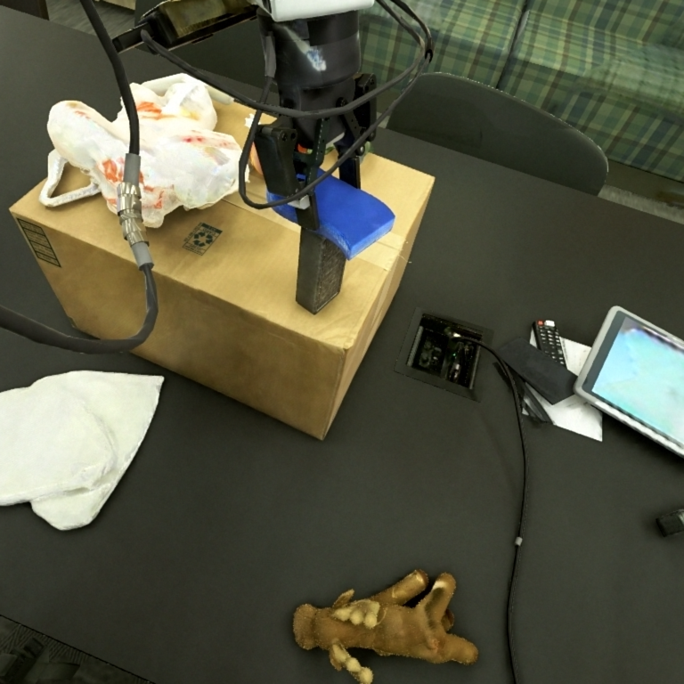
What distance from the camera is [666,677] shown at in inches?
26.13

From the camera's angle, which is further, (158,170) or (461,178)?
(461,178)

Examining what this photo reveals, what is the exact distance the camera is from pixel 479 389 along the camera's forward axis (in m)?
0.874

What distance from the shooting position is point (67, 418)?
0.736 metres

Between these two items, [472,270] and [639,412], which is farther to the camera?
[472,270]

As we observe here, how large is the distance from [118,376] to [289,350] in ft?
1.122

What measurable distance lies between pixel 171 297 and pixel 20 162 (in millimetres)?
690

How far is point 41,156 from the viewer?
1.064 metres

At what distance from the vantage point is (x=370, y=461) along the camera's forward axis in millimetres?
779

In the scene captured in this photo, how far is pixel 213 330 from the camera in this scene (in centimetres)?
65.9

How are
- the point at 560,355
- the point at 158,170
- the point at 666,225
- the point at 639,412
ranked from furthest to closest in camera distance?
the point at 666,225 > the point at 560,355 > the point at 639,412 > the point at 158,170

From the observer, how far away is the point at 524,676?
0.644 meters

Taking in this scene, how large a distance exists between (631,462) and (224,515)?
2.166ft

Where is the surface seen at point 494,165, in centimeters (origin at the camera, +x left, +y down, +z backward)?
(-38.0, -43.9, -124.5)

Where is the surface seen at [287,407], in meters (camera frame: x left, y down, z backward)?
(0.082, 0.098, -0.751)

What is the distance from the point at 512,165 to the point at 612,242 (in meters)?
0.339

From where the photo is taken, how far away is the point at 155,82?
2.474ft
